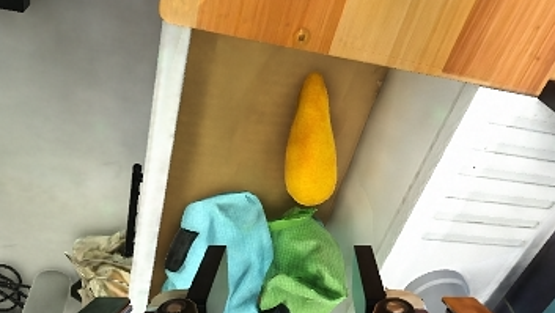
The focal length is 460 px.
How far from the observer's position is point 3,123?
841mm

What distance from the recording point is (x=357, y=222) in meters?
0.366

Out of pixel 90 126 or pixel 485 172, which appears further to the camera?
pixel 90 126

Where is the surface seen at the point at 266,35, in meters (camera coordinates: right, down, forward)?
(-0.005, -0.054, 0.204)

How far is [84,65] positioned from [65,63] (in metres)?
0.029

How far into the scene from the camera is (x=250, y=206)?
0.365m

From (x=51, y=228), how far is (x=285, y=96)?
0.845m

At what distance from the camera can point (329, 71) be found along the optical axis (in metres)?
0.323

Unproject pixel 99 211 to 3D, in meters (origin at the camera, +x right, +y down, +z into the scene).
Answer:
(-0.367, 0.113, 0.986)

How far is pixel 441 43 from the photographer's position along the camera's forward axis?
21.7 centimetres

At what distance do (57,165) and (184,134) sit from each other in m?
0.683

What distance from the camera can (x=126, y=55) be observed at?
31.28 inches

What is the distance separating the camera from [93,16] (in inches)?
29.51

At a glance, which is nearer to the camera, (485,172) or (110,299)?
(110,299)

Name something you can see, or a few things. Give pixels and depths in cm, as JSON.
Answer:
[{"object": "cable", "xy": [19, 285], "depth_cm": 106.3}, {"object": "yellow carrot toy", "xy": [305, 180], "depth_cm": 33.7}]

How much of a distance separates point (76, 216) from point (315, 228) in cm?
76.8

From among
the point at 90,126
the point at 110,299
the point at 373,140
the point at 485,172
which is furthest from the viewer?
the point at 90,126

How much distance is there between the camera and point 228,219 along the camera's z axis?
0.360 meters
